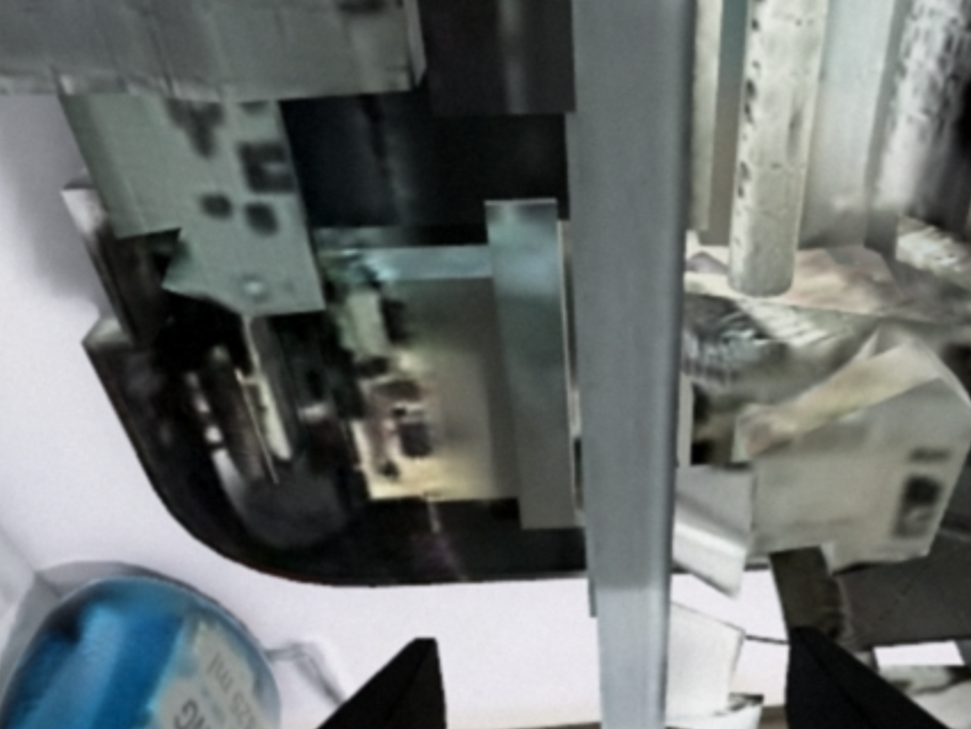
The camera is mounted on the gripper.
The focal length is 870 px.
Give the horizontal offset in the image from the fingertips to the surface at 135,276. [meters] Leave out the unit. Count right as positive.
-0.110
What's the horizontal offset of the surface at 210,472 from the tool tip in this view (meters)? Leave out the unit. Positive means right.
-0.116
How far vertically does the surface at 135,276 sit from the gripper's forward line, in the gripper's own frame (meters)? Leave out the unit. Count down as positive.
-0.018
Estimate depth: the surface at 135,276. [meters] Leave out the unit.
0.208
